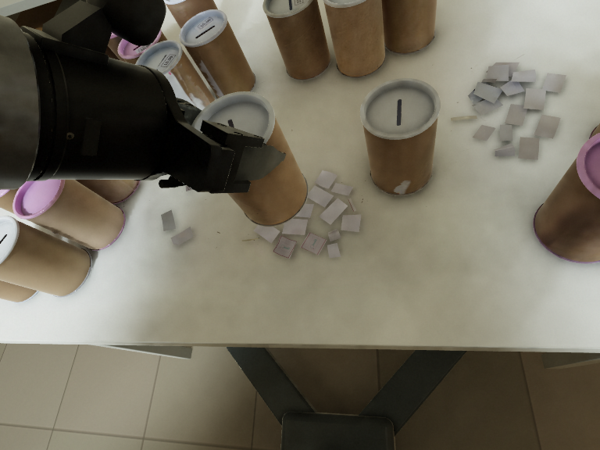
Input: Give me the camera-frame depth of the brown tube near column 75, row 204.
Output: Approximately 42.3 cm.
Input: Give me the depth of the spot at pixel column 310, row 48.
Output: Approximately 47.6 cm.
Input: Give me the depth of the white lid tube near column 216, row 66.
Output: Approximately 48.6 cm.
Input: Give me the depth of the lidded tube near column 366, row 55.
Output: Approximately 46.2 cm.
